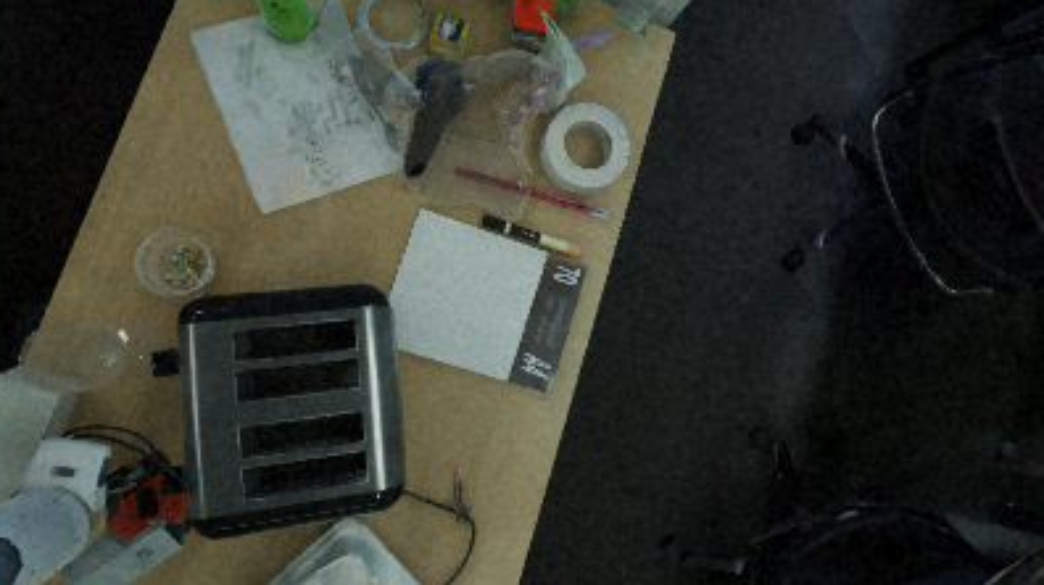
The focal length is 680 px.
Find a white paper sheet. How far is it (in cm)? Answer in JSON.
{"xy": [267, 85], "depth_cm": 100.3}
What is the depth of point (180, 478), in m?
0.769
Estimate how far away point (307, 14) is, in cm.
98.2
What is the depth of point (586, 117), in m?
1.073
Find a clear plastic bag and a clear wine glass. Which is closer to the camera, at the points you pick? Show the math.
Clear plastic bag: pixel (425, 135), depth: about 102.0 cm
Clear wine glass: pixel (69, 362), depth: about 80.8 cm
Compare the depths: 80.8 < 102.0
Closer: clear wine glass
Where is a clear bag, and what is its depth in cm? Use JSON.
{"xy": [354, 72], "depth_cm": 102.6}
